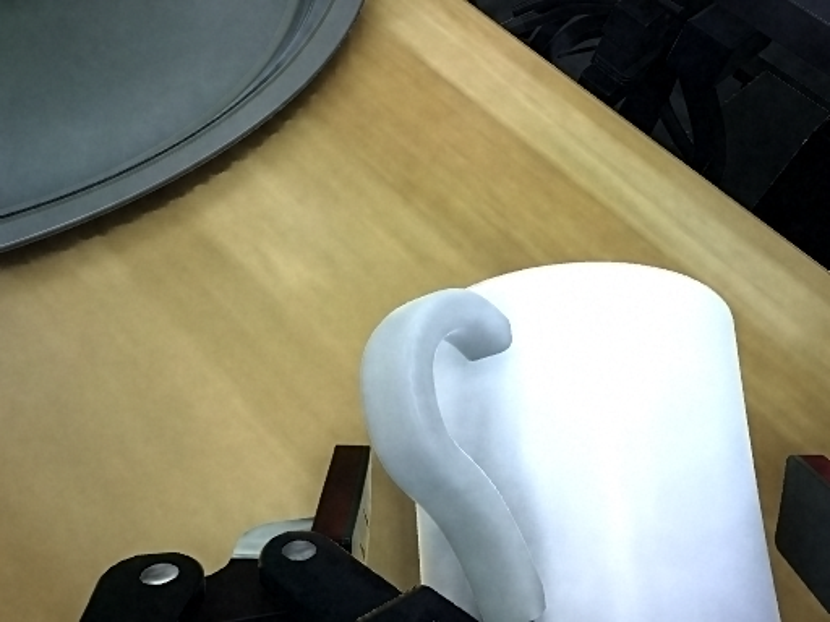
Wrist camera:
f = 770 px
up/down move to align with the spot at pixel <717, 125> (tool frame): up by 0.07 m
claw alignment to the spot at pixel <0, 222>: left by 0.14 m, up by 0.05 m
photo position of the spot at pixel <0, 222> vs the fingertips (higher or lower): higher
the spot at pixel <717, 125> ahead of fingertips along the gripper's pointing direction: 0.29 m
